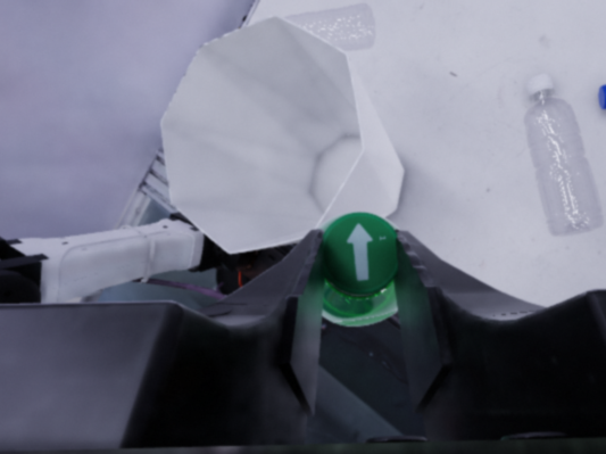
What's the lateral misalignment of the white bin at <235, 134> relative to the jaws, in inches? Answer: It comes to 5.9 in left.
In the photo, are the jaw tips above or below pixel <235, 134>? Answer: The jaw tips appear below pixel <235, 134> in the photo.
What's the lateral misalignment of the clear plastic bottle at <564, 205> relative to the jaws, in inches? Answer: It comes to 10.1 in right.
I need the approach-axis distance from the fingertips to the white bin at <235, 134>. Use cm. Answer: 29.2 cm.
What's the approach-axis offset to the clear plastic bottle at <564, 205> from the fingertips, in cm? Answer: Approx. 20.5 cm.
